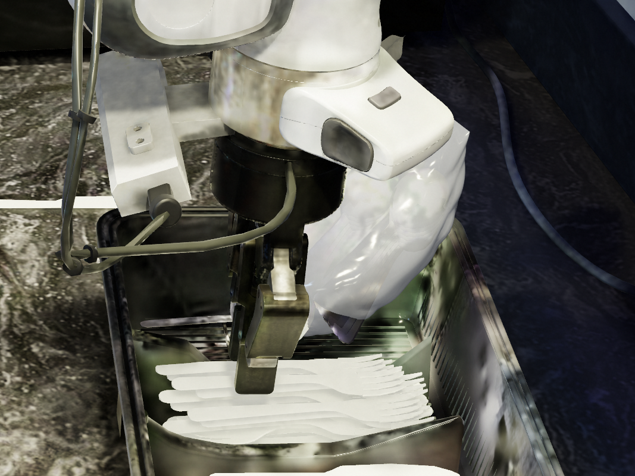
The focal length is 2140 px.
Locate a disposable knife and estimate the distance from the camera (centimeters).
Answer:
(50, 204), 150.5 centimeters

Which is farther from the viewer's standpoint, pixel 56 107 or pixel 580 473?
pixel 56 107

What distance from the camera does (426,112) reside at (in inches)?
44.30

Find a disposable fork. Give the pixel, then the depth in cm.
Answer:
(346,380), 127.3 cm

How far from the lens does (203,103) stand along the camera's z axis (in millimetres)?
1149

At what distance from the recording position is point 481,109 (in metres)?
1.69

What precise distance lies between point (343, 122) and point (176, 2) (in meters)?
0.12

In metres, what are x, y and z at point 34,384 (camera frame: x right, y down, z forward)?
(-0.176, 0.091, 1.333)

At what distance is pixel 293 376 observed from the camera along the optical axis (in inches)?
49.81

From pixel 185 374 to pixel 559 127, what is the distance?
0.52 metres

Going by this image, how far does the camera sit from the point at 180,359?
1.27m

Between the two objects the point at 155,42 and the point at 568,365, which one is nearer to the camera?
the point at 155,42

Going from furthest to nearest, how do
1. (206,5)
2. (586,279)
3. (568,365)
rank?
(586,279) > (568,365) > (206,5)

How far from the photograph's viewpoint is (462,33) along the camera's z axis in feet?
5.91

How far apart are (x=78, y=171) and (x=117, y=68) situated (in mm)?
226

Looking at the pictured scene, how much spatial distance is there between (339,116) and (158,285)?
0.32 meters

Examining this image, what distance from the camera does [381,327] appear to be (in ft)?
4.65

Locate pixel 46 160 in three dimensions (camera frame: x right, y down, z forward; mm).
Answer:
(-197, -56, 1558)

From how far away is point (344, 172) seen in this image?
1.17 metres
